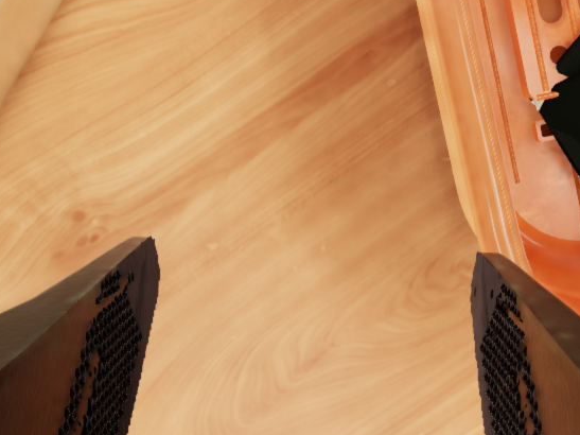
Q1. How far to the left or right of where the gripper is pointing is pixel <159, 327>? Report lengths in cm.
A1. 7.7 cm to the left

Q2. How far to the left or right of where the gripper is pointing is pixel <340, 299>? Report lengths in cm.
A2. 0.1 cm to the right

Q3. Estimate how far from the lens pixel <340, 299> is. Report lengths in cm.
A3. 36.4 cm

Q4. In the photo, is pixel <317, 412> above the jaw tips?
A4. no

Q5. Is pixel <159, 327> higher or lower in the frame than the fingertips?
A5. lower

